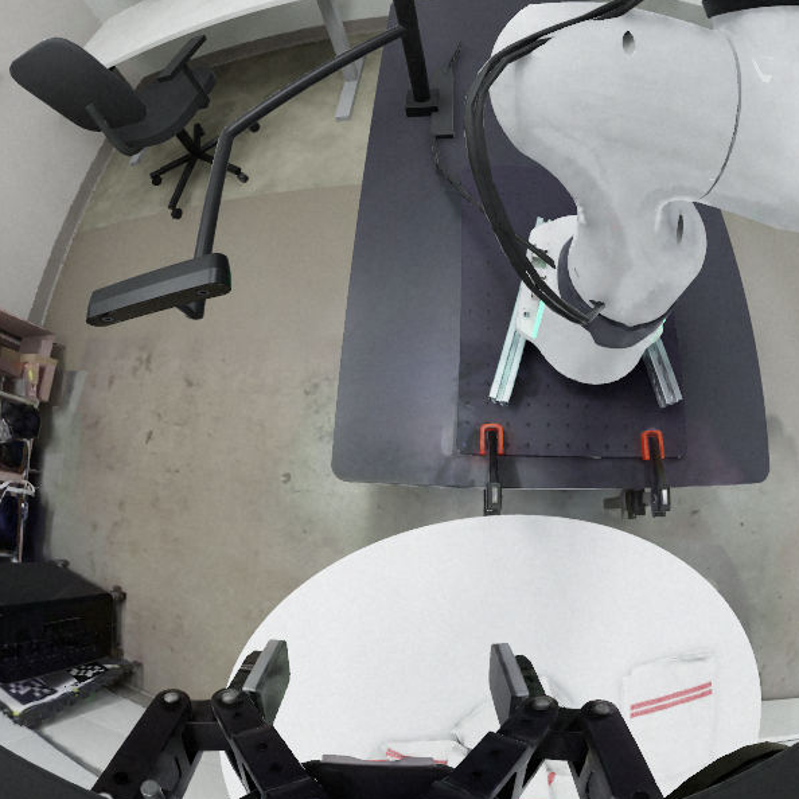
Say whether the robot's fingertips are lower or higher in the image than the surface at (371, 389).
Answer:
lower
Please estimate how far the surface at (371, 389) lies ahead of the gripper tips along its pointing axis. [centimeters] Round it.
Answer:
approximately 43 cm
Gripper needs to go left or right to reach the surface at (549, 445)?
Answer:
right
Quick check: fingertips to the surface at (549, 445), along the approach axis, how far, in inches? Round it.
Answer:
approximately 14 in
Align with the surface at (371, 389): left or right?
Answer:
left
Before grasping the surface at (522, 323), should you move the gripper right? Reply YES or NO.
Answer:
YES
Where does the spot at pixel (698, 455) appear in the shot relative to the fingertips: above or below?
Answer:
above
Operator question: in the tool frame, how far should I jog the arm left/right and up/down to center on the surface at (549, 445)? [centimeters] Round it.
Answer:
right 19 cm, up 4 cm
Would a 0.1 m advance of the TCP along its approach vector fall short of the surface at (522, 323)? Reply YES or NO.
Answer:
YES
